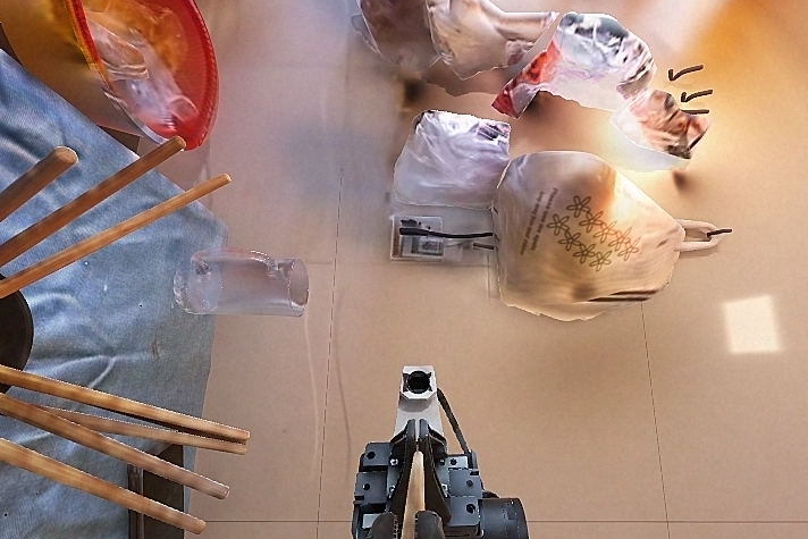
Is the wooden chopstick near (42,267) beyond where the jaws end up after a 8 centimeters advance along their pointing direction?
Yep.

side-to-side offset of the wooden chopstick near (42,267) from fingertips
7.6 inches to the left, approximately.

